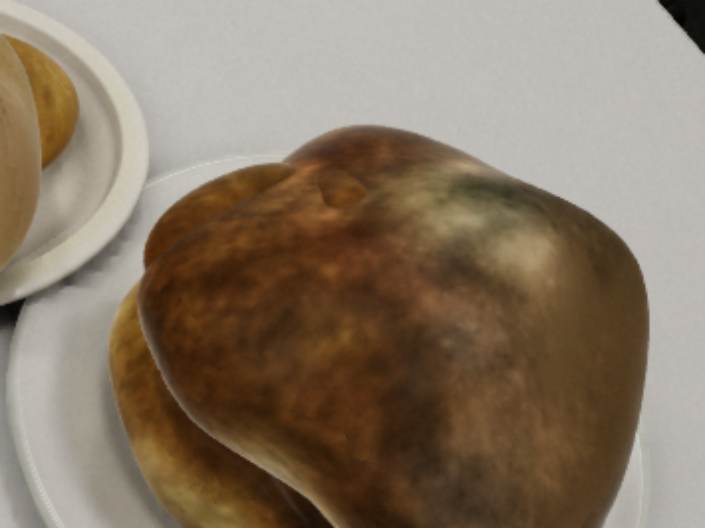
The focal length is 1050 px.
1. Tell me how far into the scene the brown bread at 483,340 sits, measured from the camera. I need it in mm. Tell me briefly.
Maybe 222 mm.
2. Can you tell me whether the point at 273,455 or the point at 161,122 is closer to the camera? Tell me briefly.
Closer: the point at 273,455
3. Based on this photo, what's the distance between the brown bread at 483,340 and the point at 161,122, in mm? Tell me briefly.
~189 mm
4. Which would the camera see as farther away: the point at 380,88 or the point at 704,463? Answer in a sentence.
That's the point at 380,88.
